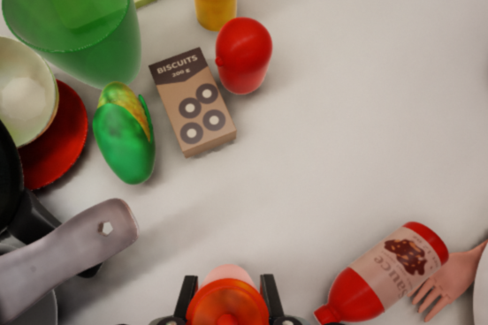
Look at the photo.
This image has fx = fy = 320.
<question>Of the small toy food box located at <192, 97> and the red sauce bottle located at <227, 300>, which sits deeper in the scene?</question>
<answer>small toy food box</answer>
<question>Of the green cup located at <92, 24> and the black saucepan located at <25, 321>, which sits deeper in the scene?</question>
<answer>green cup</answer>
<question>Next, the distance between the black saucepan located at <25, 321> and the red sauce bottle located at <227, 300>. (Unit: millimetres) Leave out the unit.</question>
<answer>125</answer>
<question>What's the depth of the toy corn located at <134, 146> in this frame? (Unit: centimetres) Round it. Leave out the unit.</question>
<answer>21</answer>
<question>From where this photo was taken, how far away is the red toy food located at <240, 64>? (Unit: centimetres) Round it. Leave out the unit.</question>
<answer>21</answer>
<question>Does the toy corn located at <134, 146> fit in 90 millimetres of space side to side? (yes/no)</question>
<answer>Yes.</answer>
